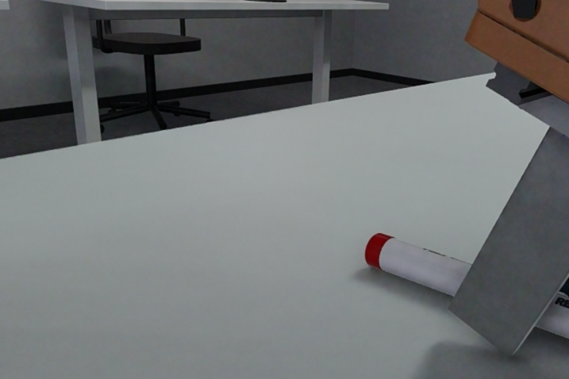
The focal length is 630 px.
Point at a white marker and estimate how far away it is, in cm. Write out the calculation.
Location: (428, 269)
Edges: (410, 279), (421, 247)
Size in pixels = sqrt((421 - 410)^2 + (279 - 247)^2) = 34 px
Real size: about 1.2 cm
Depth = focal length * real size / size in pixels = 630 * 1.2 / 34 = 22.2 cm
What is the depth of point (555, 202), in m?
0.161
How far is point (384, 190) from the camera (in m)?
0.327
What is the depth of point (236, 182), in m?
0.323
